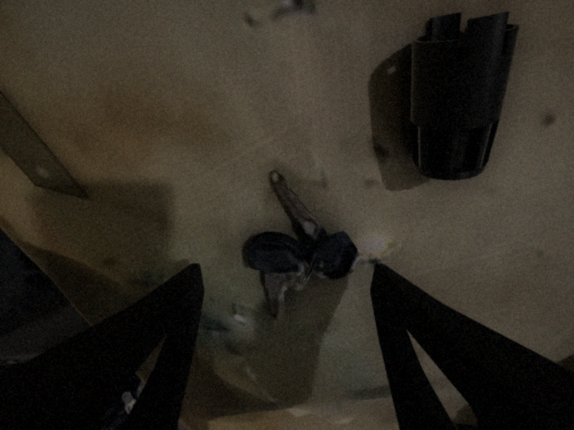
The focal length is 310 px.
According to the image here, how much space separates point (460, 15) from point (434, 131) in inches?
1.29

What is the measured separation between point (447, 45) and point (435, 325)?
2.62 inches

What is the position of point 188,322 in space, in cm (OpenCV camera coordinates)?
(-3.2, 3.5, 10.2)

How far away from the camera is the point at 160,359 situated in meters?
0.095

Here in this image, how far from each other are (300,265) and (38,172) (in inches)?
4.08

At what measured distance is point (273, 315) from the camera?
14.1 cm

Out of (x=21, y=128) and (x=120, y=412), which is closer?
(x=21, y=128)

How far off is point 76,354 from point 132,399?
19.04 inches

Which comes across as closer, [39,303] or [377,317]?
[377,317]

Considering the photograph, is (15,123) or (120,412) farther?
(120,412)

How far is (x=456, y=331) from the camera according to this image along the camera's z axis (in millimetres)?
67

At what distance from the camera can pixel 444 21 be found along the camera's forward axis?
3.58 inches

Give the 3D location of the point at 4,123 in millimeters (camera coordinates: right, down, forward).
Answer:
(-96, -31, 107)

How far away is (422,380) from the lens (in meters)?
0.092

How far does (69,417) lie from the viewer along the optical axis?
0.158 ft

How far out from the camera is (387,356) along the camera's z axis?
100 mm

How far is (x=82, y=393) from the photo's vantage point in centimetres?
5.1
